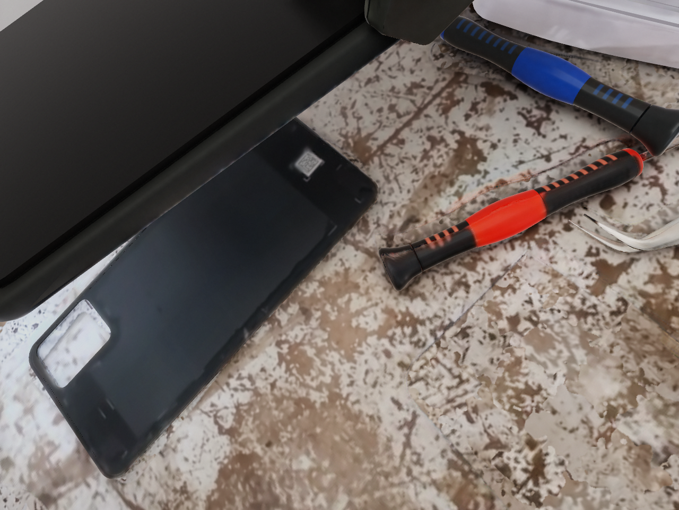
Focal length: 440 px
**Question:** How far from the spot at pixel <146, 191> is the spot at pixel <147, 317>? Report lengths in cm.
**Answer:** 13

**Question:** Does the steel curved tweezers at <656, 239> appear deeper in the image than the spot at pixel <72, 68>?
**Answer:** yes

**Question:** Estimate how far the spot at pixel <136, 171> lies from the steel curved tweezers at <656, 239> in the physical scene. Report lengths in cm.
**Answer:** 15

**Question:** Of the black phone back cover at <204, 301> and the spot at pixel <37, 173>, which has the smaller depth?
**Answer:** spot at pixel <37, 173>

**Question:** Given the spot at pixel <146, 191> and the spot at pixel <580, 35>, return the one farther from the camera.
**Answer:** spot at pixel <580, 35>

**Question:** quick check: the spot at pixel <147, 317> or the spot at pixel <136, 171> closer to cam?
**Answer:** spot at pixel <136, 171>

